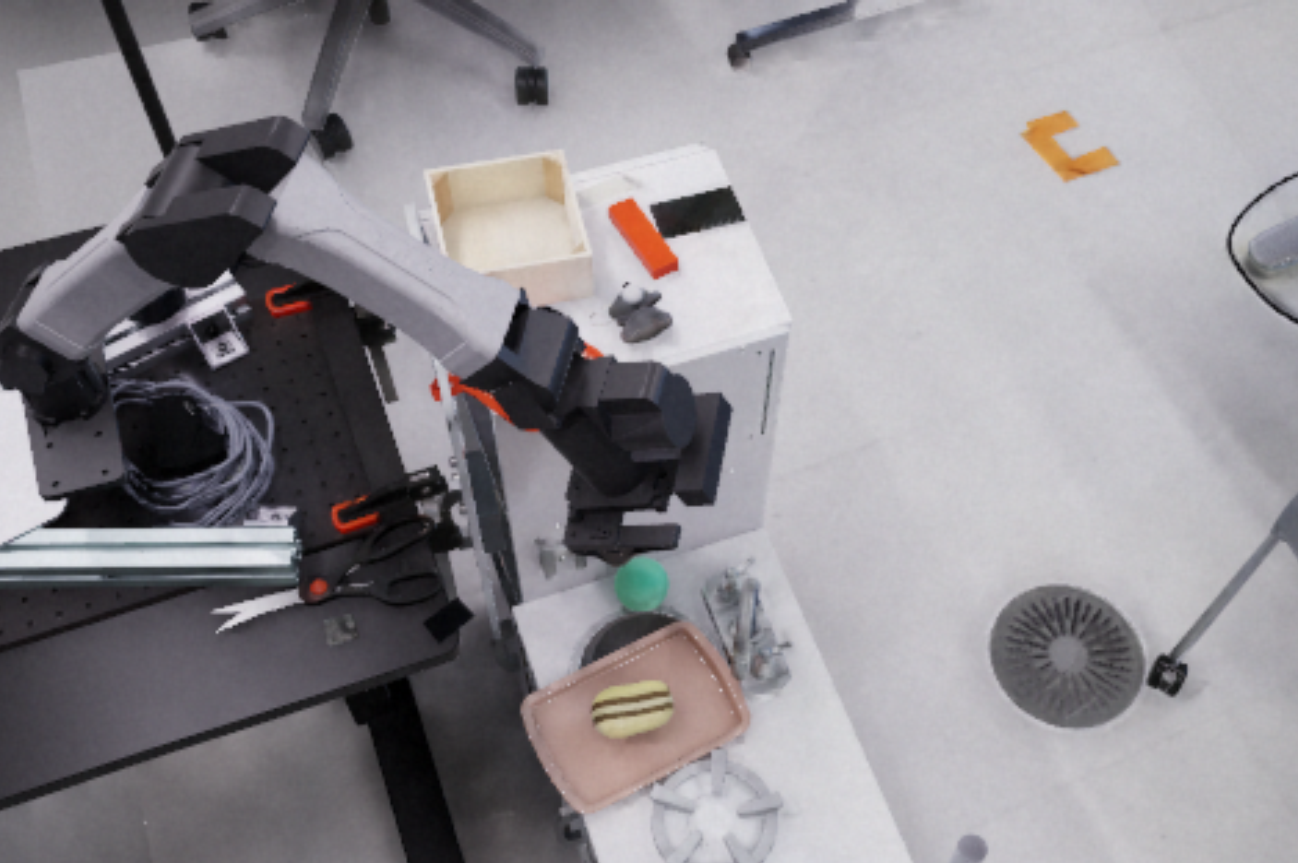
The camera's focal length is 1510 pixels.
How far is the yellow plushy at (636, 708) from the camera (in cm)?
156.6
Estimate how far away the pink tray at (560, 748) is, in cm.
168.8
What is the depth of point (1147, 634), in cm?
222.8
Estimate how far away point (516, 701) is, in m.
2.102
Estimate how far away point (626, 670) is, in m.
1.650
